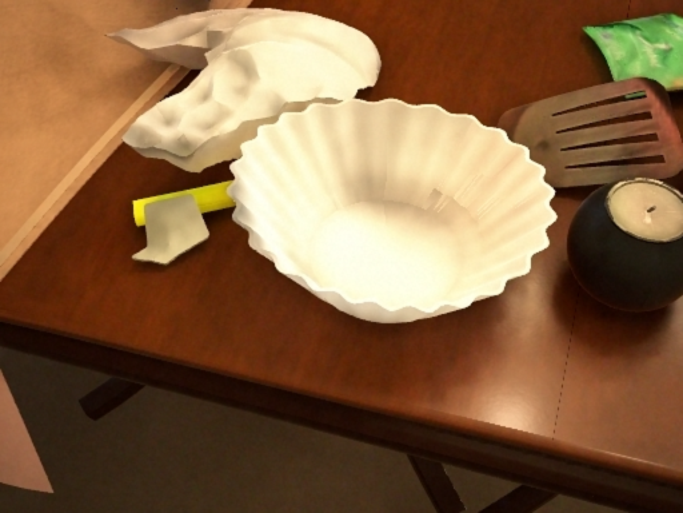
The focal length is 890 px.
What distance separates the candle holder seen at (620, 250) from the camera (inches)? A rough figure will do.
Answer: Around 17in.
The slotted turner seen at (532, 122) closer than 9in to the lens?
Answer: Nope.
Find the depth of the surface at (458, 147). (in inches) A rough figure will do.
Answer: That's 20in.
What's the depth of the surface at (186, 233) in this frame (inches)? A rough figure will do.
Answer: Estimated at 19in.
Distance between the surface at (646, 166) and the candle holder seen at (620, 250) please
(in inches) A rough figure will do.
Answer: About 4in, straight-line.
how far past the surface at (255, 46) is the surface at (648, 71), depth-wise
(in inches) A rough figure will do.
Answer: Roughly 3in.
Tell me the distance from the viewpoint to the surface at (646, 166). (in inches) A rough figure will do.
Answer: 20in, roughly.
